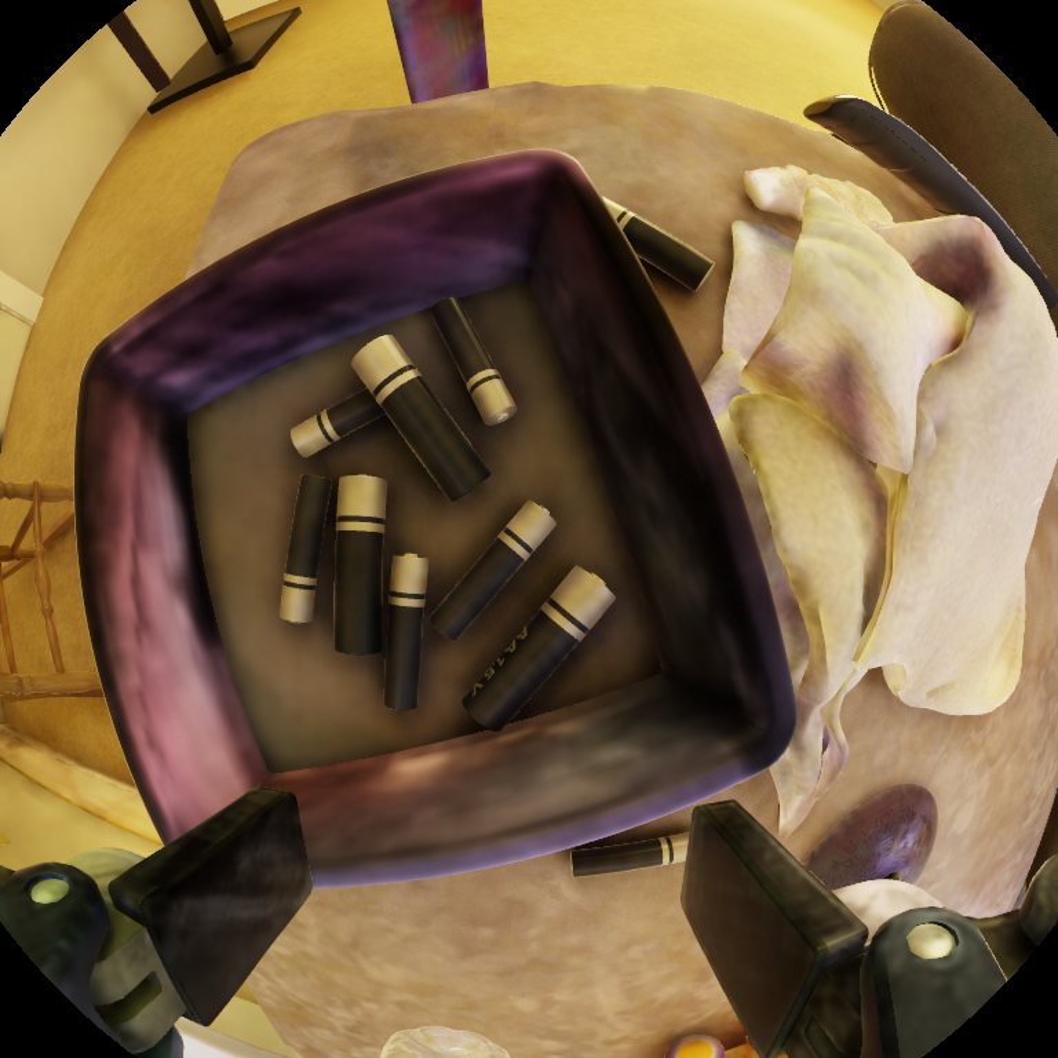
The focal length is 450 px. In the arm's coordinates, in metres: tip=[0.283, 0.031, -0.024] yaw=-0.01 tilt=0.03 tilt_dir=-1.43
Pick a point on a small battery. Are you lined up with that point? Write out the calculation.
Small battery: pixel (400, 635)
Going straight down, the gripper lands at: (506, 732)
Offset right in the image ≈ -0.028 m
Offset up in the image ≈ 0.029 m
Image right, in the arm's axes = (cos(yaw), sin(yaw)) = (cos(-0.01), sin(-0.01)) = (1.000, -0.010)
Image up, in the arm's axes = (-sin(yaw), cos(yaw)) = (0.010, 1.000)
Move = offset right × image right + offset up × image up = -0.028 × (1.000, -0.010) + 0.029 × (0.010, 1.000) = (-0.028, 0.029) m
New position = tip + move = (0.283, 0.031) + (-0.028, 0.029) = (0.255, 0.060) m
Distance to move = √((-0.028)² + 0.029²) = 0.040 m
Lined up (within 0.02 m)? 0.040 ≥ 0.02, so no
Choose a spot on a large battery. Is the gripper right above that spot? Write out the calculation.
Large battery: pixel (564, 634)
Going straight down, the gripper lands at: (506, 732)
Offset right in the image ≈ 0.015 m
Offset up in the image ≈ 0.030 m
Image right, in the arm's axes = (cos(yaw), sin(yaw)) = (cos(-0.01), sin(-0.01)) = (1.000, -0.010)
Image up, in the arm's axes = (-sin(yaw), cos(yaw)) = (0.010, 1.000)
Move = offset right × image right + offset up × image up = 0.015 × (1.000, -0.010) + 0.030 × (0.010, 1.000) = (0.015, 0.030) m
New position = tip + move = (0.283, 0.031) + (0.015, 0.030) = (0.298, 0.061) m
Distance to move = √(0.015² + 0.030²) = 0.034 m
Lined up (within 0.02 m)? 0.034 ≥ 0.02, so no
